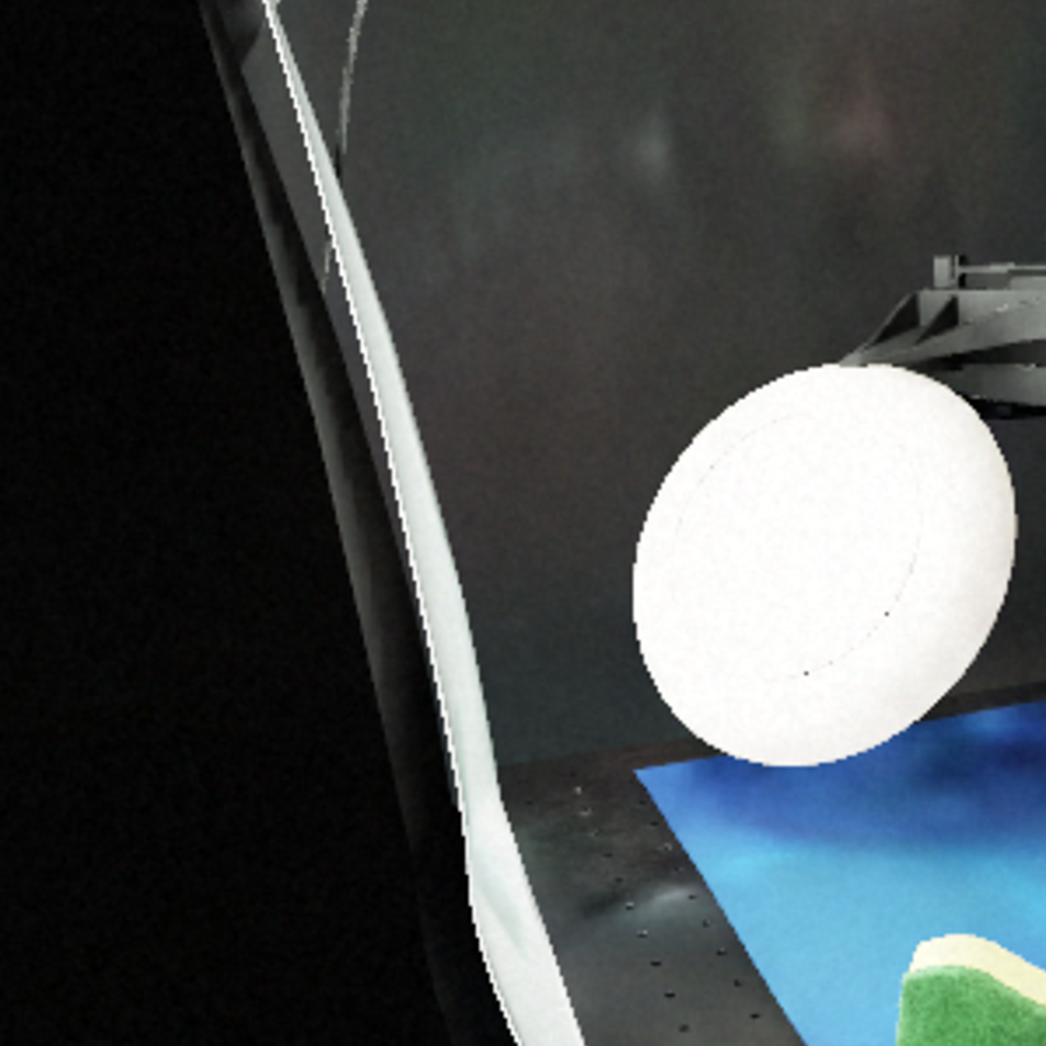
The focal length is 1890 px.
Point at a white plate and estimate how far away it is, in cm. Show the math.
Position in the image: (767, 557)
Edges: (675, 711), (974, 412)
Apparent size = sqrt((974 - 675)^2 + (711 - 412)^2) = 423 px
Real size ≈ 19.2 cm
Depth = focal length * real size / apparent size = 1890 * 19.2 / 423 = 85.8 cm
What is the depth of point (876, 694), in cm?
83.3
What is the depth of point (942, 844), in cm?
91.4
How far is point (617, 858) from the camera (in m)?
0.939
